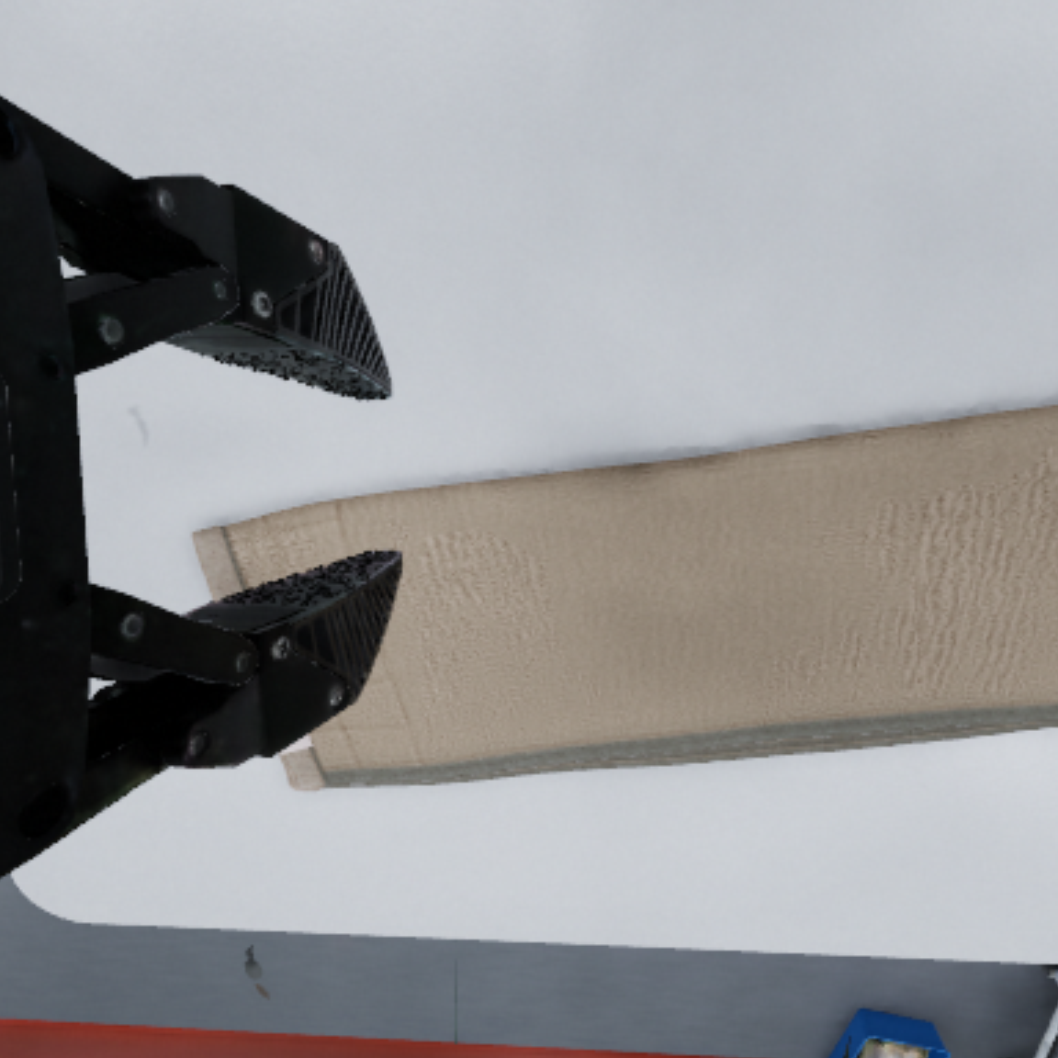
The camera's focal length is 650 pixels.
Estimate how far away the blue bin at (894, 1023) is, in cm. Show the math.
Actual span ≈ 22.6 cm
Opposite edges: (840, 1035), (938, 1035)
Span in the image = 938 - 840 = 98 px
Depth = focal length × actual span / span in the image = 650 × 22.6 / 98 = 149.9 cm
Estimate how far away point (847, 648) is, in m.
0.32
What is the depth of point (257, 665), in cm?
12.1
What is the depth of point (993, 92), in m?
0.24
